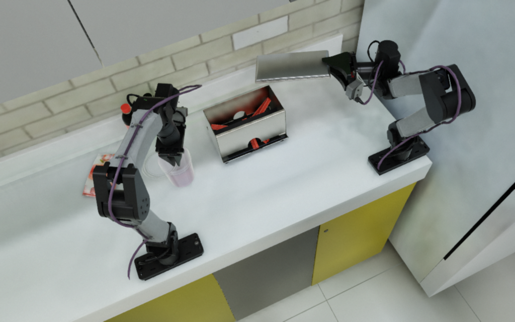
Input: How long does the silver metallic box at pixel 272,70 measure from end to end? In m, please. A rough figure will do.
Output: Taking its longest dimension, the silver metallic box at pixel 272,70 measures about 0.2 m.
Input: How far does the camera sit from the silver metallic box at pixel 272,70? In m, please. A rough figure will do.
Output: The silver metallic box at pixel 272,70 has a depth from the camera of 1.3 m.
